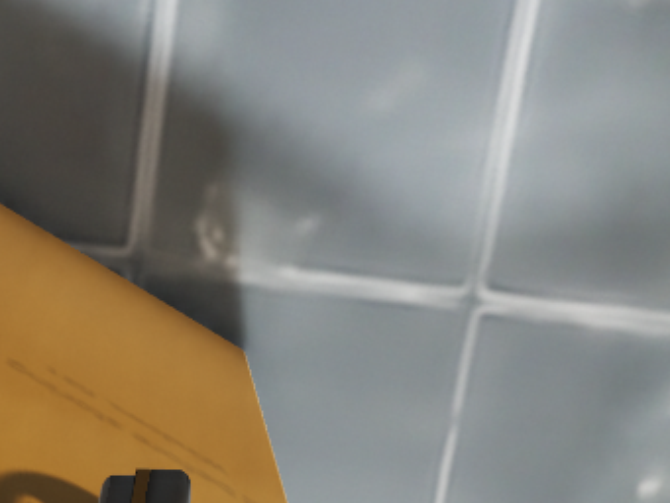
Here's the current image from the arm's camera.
Quick one: depth of pixel (450, 435)?
(1) 22.3 centimeters (2) 66.3 centimeters (3) 38.4 centimeters (4) 114.3 centimeters
3
What's the depth of pixel (667, 219) in this frame?
(1) 18.7 centimeters (2) 37.7 centimeters
2
Work out how far pixel (401, 116) is from the camera's viewpoint.
(1) 17.1 centimeters (2) 36.0 centimeters
2
Quick one: depth of pixel (193, 276)?
(1) 36.3 centimeters (2) 12.3 centimeters (3) 17.7 centimeters (4) 25.3 centimeters
1
how far away is pixel (500, 327) from the camera in this shot
(1) 37.8 centimeters (2) 24.5 centimeters
1
